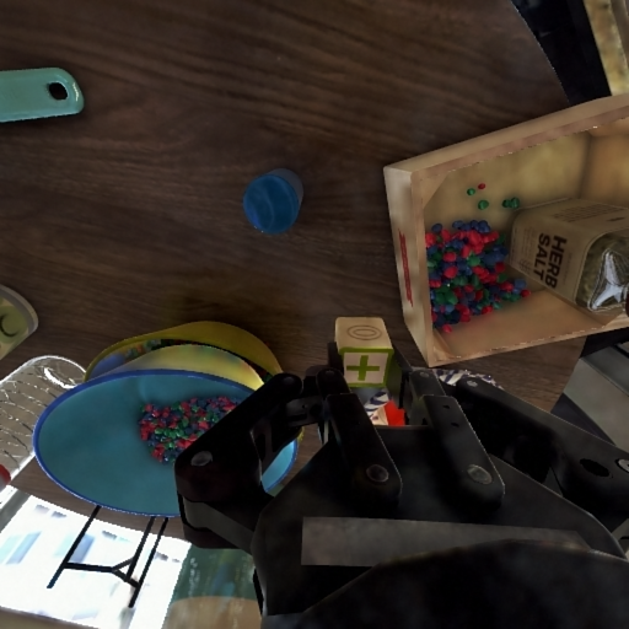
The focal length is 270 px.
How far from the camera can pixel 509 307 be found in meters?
0.22

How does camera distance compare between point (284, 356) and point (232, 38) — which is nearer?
point (232, 38)

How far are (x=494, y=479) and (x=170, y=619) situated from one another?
0.39m

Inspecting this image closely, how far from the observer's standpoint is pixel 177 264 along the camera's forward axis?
8.86 inches

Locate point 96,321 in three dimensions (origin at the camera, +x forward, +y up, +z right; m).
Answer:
(0.254, -0.006, -0.203)

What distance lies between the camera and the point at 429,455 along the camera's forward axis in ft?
0.27

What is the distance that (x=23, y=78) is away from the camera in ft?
0.51

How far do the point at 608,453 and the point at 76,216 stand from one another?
316mm

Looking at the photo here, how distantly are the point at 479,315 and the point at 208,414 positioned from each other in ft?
0.84

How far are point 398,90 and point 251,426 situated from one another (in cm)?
20.3

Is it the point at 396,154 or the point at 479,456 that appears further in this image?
the point at 396,154

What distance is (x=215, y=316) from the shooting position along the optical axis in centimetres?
25.1

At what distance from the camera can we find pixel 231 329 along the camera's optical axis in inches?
8.97

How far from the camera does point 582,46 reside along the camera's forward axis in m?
0.39

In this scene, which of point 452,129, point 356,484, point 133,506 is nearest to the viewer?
point 356,484

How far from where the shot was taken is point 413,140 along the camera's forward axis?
179 mm

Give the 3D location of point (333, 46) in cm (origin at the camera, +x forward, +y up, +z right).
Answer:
(15.6, 15.4, 1.1)
